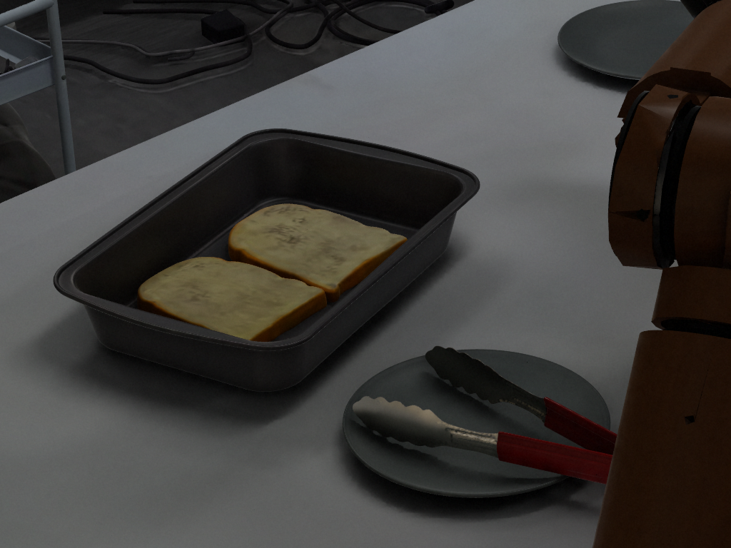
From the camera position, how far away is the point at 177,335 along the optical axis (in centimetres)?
176.3

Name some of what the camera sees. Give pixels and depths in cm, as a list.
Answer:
- dark grey baking tray (274, 163): 207.1 cm

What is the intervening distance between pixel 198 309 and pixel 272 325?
6.8 cm

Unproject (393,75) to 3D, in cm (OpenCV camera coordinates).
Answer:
(2.9, -20.5, 232.0)

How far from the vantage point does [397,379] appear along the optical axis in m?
1.781

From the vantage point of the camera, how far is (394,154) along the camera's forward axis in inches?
79.80

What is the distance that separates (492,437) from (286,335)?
269 millimetres

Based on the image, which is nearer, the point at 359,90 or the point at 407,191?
the point at 407,191

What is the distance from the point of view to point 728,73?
4.127 feet

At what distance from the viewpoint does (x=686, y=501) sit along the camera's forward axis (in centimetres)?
112.7

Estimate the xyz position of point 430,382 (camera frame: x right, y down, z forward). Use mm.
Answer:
(51, 86, 1784)

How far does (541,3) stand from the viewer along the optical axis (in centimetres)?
247.3

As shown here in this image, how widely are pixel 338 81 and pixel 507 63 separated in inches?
7.03

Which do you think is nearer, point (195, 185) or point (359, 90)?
point (195, 185)

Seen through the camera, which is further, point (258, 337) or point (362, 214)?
point (362, 214)

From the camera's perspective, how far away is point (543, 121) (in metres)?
2.212

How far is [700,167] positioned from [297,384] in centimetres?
69.1

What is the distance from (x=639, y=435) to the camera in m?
1.153
